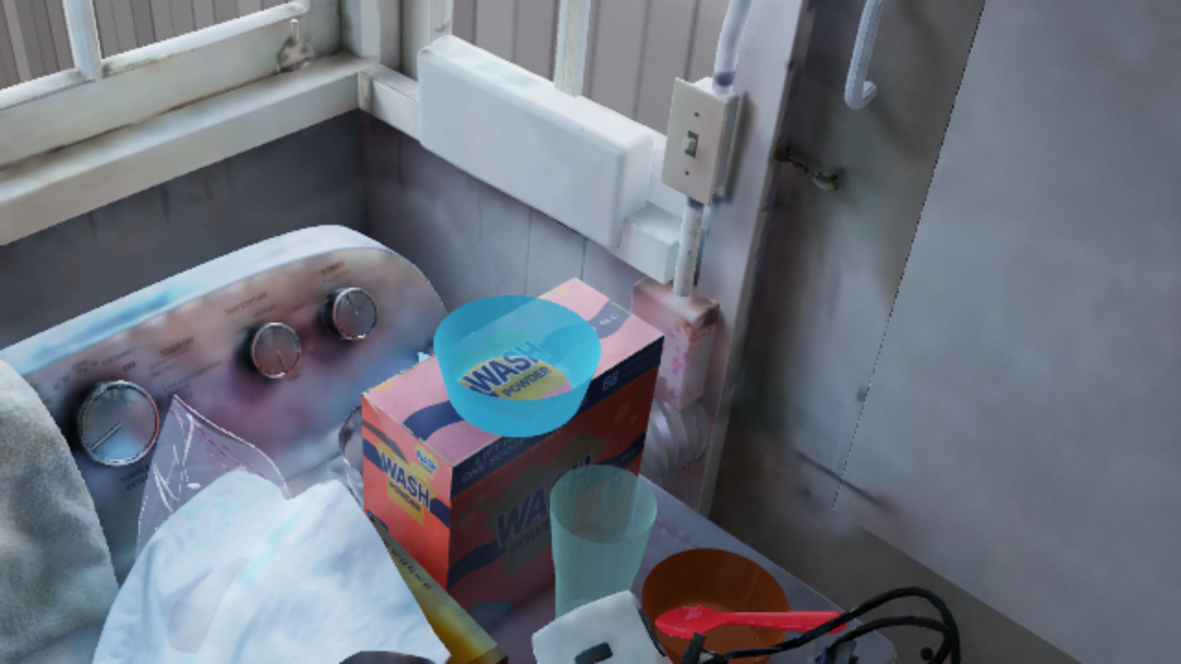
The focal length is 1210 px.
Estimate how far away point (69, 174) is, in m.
1.139
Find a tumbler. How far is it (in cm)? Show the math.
Position in the image: (584, 530)
Edge pixels: (552, 543), (649, 538)
Apparent size = sqrt((649 - 552)^2 + (543 - 538)^2) = 97 px
True size: about 7.4 cm
Distance = focal length * true size / apparent size = 1210 * 7.4 / 97 = 92.3 cm
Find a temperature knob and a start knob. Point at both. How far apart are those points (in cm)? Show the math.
Temperature knob: pixel (264, 340), depth: about 104.6 cm
Start knob: pixel (360, 316), depth: about 111.0 cm
Offset across the image: about 7.4 cm
Depth offset = 111.0 - 104.6 = 6.4 cm
Straight-line distance = sqrt(offset across the image^2 + depth offset^2) = sqrt(7.4^2 + 6.4^2) = 9.8 cm
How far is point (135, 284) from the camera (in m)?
1.286
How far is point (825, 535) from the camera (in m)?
1.236
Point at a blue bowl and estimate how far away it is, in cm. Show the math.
Position in the image: (473, 332)
Edge pixels: (439, 366), (597, 366)
Apparent size = 597 - 439 = 158 px
True size: about 11.4 cm
Distance = focal length * true size / apparent size = 1210 * 11.4 / 158 = 87.3 cm
